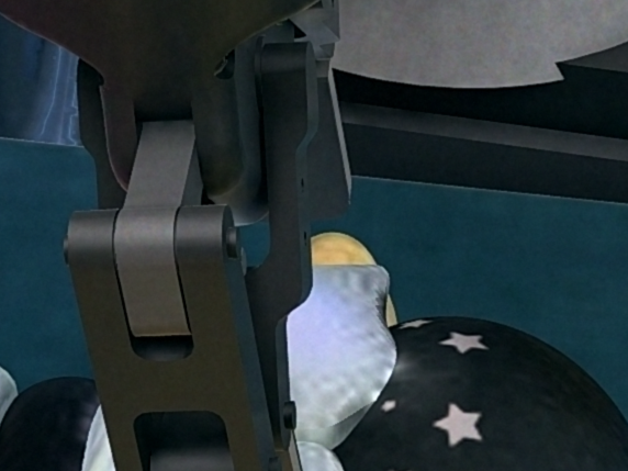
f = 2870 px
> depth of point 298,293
About 0.478 m
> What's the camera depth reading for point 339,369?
About 0.545 m
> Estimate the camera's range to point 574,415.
About 0.547 m
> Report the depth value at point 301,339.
About 0.549 m
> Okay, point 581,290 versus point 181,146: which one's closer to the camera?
Point 181,146
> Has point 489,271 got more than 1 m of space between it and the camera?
No
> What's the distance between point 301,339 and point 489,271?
About 0.160 m
